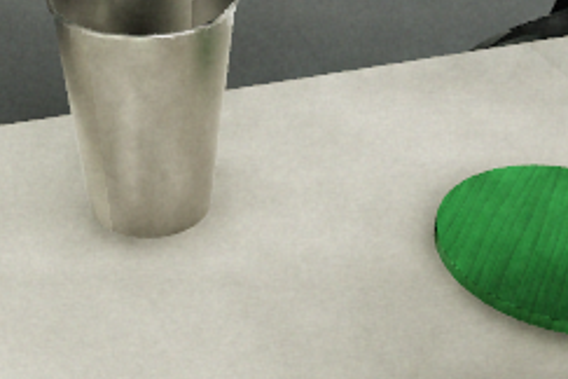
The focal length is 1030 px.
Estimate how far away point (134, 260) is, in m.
0.35
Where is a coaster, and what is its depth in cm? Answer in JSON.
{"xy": [545, 223], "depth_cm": 35.1}
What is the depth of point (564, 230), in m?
0.35
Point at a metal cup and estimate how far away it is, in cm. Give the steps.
Pixel: (157, 90)
Edge pixels: (68, 95), (223, 95)
Apparent size = 223 − 68 = 155 px
True size ≈ 5.0 cm
Distance from the camera = focal length × true size ÷ apparent size = 1030 × 5.0 ÷ 155 = 33.2 cm
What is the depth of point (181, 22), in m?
0.36
